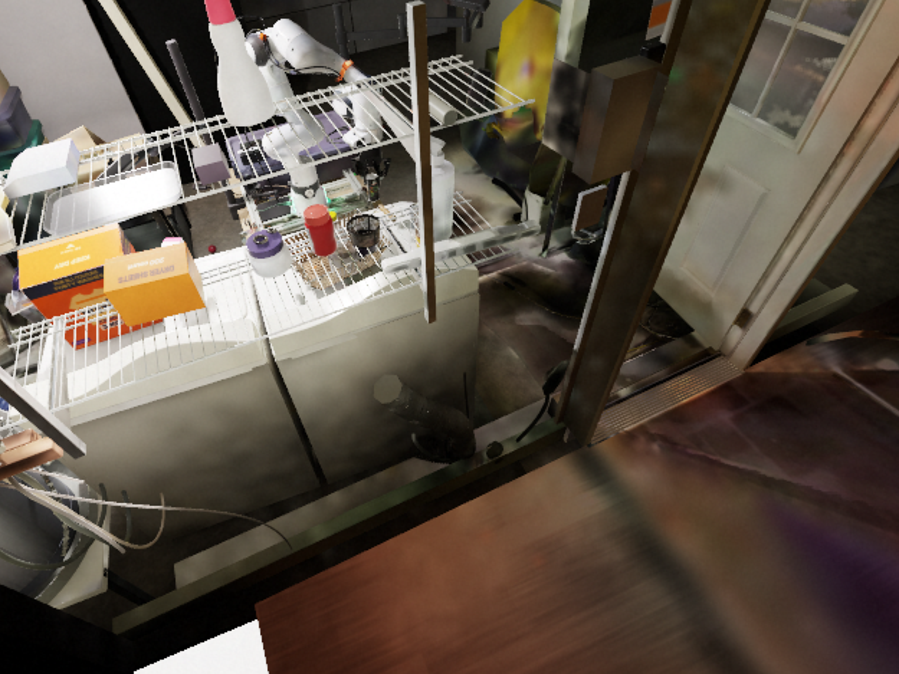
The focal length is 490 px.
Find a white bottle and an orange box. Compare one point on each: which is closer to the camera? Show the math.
White bottle: at (240, 68), depth: about 92.9 cm
Orange box: at (147, 273), depth: about 109.6 cm
Depths: 92.9 < 109.6
Answer: white bottle
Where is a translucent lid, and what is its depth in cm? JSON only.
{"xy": [59, 220], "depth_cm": 80.4}
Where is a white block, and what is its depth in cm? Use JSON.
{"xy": [42, 176], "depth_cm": 86.9}
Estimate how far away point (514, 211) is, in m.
3.344
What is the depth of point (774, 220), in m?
1.765
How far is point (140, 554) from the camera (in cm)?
200.3
